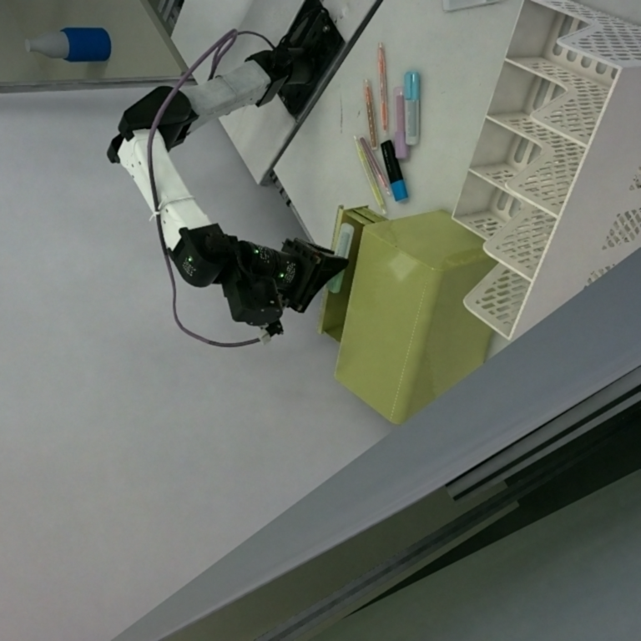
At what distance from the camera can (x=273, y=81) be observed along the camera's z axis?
1352 millimetres

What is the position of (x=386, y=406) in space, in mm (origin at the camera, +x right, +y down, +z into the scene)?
(106, 136, 1245)

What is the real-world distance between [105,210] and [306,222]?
39.7cm

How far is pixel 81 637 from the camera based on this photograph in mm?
1061

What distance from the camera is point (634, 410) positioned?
1982 mm

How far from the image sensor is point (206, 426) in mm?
1322

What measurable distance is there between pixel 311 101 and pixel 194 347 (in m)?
0.523

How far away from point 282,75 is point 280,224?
1.196 feet

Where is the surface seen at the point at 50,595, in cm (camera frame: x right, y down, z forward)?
(-36.9, 37.6, 107.0)

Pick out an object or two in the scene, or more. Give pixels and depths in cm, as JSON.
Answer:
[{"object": "white file rack", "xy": [602, 205], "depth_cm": 89.0}, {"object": "light blue capped highlighter", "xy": [413, 127], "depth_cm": 130.7}, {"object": "green capped highlighter", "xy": [345, 234], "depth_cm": 126.3}, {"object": "purple capped highlighter", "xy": [401, 98], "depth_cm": 131.1}]

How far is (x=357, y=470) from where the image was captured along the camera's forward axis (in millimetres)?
295

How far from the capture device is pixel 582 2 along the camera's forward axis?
105.3cm

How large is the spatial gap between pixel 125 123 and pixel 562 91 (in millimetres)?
625

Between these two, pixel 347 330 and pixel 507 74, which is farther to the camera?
pixel 347 330

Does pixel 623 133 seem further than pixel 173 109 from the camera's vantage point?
No

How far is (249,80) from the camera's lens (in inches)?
52.39

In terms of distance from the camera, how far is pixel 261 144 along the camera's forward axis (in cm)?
163.5

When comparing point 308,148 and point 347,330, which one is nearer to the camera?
point 347,330
